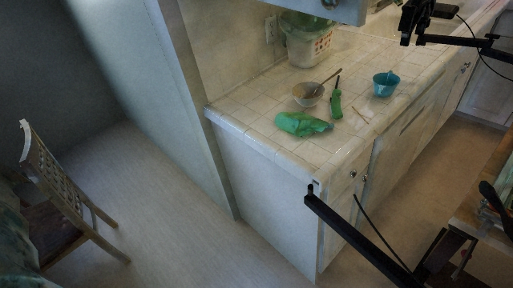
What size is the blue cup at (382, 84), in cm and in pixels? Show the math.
Physical size ~ 10.1 cm
Edge pixels: (372, 84), (398, 84)
Size in the image = 398 - 372 = 26 px
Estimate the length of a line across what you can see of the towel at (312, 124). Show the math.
Physical size ~ 21.0 cm
Edge pixels: (275, 124), (334, 124)
Size in the image = 334 - 275 = 59 px
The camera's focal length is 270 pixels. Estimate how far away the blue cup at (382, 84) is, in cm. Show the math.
Distance = focal length * physical size / size in the image = 270 * 10.1 / 26 = 104.9 cm
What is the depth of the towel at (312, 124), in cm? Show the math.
Distance = focal length * physical size / size in the image = 270 * 21.0 / 59 = 96.1 cm
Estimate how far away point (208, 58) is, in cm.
107.4
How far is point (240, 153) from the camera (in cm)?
118.0
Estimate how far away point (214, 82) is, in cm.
114.6
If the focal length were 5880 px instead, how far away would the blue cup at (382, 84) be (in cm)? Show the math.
Distance = focal length * physical size / size in the image = 5880 * 10.1 / 26 = 2284.2 cm
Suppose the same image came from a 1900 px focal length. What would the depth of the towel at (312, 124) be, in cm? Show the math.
Distance = focal length * physical size / size in the image = 1900 * 21.0 / 59 = 676.3 cm
